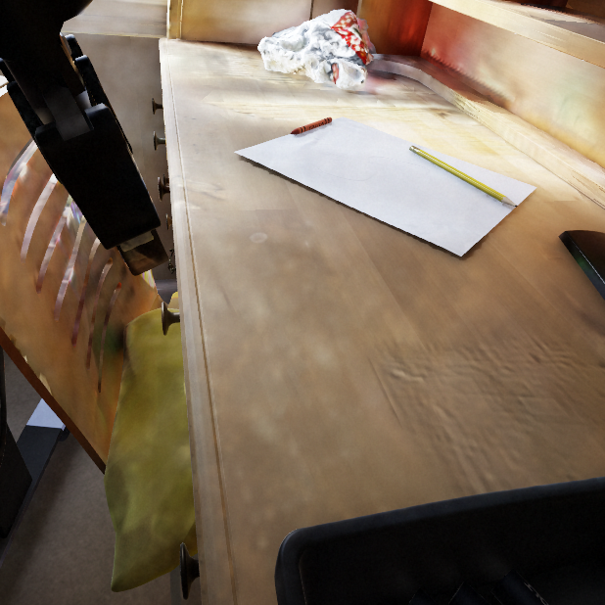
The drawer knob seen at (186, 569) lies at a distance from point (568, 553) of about 20.7 cm.
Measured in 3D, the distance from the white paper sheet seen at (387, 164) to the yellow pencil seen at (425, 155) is 5.6 cm.
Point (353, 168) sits 53.5 cm from the camera.
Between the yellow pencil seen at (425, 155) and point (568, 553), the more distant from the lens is the yellow pencil seen at (425, 155).
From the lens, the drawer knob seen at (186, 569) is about 28.4 cm away.
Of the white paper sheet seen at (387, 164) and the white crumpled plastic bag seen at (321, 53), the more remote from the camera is the white crumpled plastic bag.
